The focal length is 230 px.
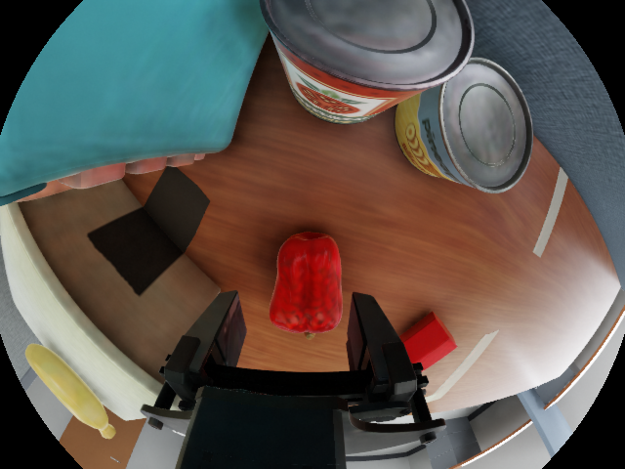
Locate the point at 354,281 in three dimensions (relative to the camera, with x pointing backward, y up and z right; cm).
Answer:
(-16.3, -3.5, 3.1)

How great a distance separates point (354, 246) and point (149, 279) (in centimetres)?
13.7

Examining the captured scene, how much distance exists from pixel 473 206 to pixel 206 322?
0.609 ft

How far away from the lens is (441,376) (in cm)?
22.1

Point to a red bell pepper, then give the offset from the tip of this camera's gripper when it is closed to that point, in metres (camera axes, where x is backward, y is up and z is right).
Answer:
(298, 310), offset (-0.017, -0.004, 0.001)

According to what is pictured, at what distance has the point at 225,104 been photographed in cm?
8.7

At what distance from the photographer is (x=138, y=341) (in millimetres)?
81

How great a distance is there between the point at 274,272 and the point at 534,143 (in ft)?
0.831

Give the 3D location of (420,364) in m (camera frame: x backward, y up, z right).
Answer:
(-0.068, -0.049, 0.040)

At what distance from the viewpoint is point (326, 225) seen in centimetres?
14.7

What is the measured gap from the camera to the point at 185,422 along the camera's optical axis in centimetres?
4.1

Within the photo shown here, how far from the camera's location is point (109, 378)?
0.067m

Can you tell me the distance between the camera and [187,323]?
4.58 inches

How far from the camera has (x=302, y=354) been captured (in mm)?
193

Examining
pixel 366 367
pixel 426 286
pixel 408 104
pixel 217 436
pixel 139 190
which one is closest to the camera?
pixel 217 436

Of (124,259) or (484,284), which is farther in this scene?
(484,284)

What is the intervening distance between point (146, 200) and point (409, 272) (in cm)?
21.0

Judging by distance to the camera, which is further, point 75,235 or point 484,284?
point 484,284
